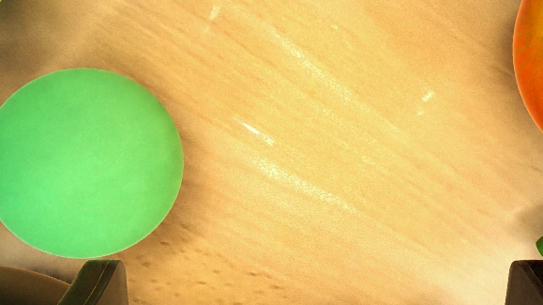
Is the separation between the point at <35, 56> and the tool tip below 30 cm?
yes
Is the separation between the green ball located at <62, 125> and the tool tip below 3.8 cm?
no
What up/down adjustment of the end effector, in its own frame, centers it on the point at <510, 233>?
3.4 cm down
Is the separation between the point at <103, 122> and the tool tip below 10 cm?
yes
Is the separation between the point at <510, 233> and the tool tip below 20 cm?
yes
